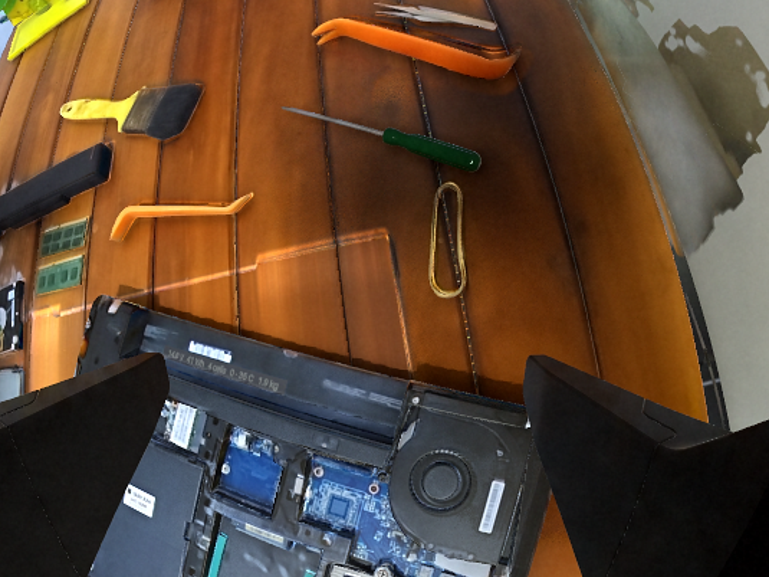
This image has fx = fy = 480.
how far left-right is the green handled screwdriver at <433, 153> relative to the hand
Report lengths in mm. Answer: right: 43
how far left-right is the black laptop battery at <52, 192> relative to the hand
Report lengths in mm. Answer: left: 320
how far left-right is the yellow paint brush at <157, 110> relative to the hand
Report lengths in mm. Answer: left: 207
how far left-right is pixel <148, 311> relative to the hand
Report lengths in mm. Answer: left: 174
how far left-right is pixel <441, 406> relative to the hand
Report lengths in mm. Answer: right: 42
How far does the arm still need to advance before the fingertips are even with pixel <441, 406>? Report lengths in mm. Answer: 140
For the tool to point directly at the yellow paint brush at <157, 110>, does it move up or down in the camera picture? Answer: up
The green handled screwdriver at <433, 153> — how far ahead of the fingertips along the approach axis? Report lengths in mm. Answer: 248
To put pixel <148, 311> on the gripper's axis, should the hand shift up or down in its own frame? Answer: down
